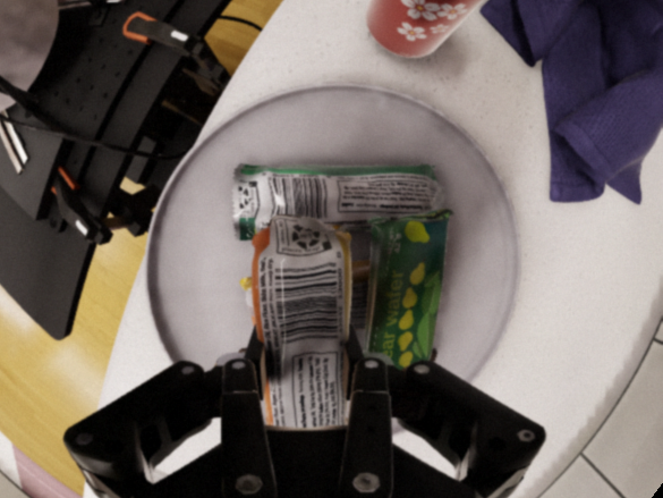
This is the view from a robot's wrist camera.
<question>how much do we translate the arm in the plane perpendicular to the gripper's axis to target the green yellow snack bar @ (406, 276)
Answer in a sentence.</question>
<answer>For a straight-on approach to the green yellow snack bar @ (406, 276), shift the end effector 5.3 centimeters to the right and 3.2 centimeters up.</answer>
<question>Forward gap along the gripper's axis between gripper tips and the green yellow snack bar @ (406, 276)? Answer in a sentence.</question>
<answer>The forward distance from the fingertips along the gripper's pointing direction to the green yellow snack bar @ (406, 276) is 0.6 centimeters.</answer>
